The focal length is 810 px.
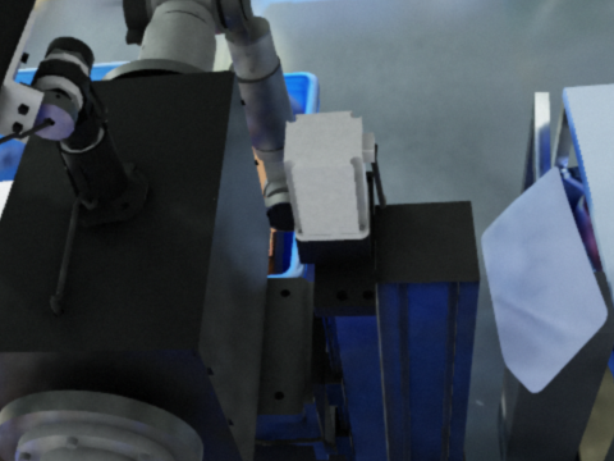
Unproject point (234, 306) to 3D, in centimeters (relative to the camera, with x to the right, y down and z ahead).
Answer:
(-6.0, 6.3, 67.5)

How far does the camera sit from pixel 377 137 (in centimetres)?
246.7

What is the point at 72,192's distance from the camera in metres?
0.643

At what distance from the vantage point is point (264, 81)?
38.82 inches

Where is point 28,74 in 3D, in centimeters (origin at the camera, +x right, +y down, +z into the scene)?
(-60.3, -33.8, 172.7)

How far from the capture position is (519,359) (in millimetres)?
1326

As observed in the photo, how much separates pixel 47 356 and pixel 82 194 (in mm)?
130

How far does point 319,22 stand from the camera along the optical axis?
2852 millimetres

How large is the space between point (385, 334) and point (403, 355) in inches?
2.34

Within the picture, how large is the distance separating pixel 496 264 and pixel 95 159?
99.0 cm

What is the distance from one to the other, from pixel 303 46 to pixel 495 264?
1537 mm

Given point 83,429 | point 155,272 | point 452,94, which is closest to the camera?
point 83,429

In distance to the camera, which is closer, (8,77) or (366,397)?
(8,77)

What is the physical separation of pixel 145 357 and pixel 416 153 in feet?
6.332

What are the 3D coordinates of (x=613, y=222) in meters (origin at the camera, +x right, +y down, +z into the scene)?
(0.560, -0.015, 1.540)

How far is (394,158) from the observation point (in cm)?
240.7

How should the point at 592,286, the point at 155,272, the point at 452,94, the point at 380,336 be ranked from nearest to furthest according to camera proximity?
the point at 155,272, the point at 380,336, the point at 592,286, the point at 452,94

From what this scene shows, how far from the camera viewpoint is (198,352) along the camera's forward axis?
0.546m

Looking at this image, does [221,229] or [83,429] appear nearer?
[83,429]

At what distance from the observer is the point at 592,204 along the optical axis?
1571 millimetres

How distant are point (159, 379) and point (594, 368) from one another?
3.426ft

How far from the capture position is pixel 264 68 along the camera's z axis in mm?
979
